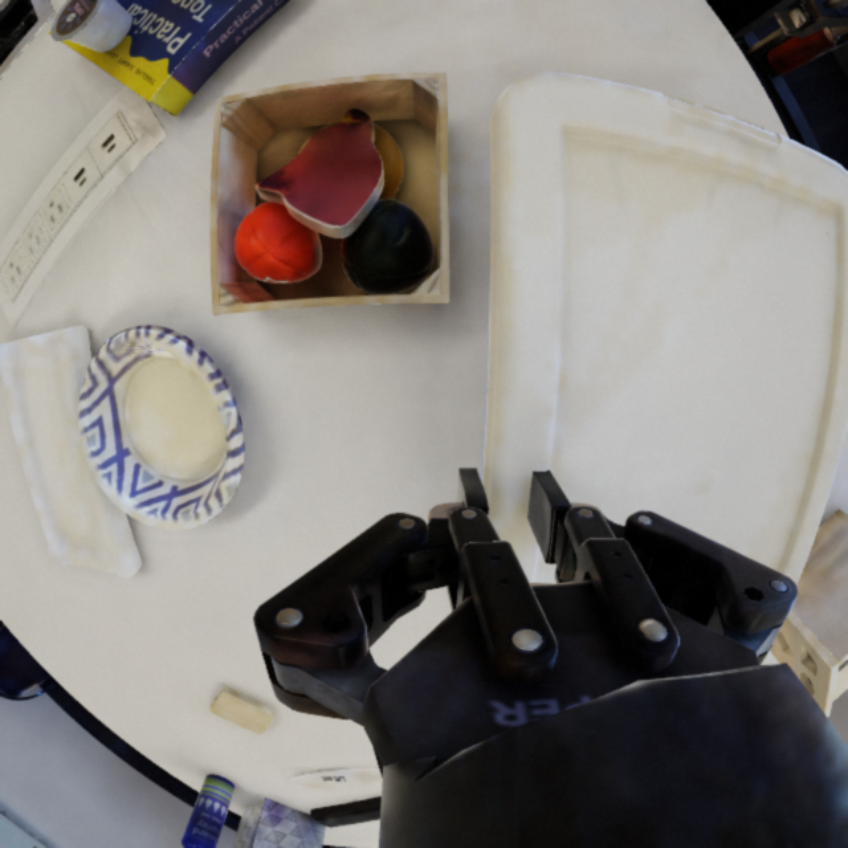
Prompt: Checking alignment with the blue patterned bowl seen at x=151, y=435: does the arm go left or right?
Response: My answer: left.

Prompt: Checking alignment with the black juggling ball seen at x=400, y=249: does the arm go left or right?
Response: My answer: left.

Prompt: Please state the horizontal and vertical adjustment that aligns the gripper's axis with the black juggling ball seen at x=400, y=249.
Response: The sideways and vertical offset from the gripper's axis to the black juggling ball seen at x=400, y=249 is 4.4 cm to the left and 10.0 cm up.

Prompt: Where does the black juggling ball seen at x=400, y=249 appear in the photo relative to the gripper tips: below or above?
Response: In the photo, the black juggling ball seen at x=400, y=249 is above the gripper tips.

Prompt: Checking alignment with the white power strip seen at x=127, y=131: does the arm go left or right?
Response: My answer: left.

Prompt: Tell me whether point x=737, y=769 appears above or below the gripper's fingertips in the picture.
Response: In the picture, point x=737, y=769 is below the gripper's fingertips.

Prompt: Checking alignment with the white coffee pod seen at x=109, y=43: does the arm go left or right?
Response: My answer: left.

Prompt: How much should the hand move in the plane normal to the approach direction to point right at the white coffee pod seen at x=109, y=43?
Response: The gripper should go 25.7 cm to the left and 28.8 cm up.

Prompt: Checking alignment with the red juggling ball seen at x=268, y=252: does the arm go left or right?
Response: My answer: left.

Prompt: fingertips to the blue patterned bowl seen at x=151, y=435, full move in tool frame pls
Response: The hand-frame displacement from the fingertips to the blue patterned bowl seen at x=151, y=435 is 25.0 cm to the left, 2.1 cm down and 12.9 cm forward.

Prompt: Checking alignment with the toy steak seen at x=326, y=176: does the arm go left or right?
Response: My answer: left.

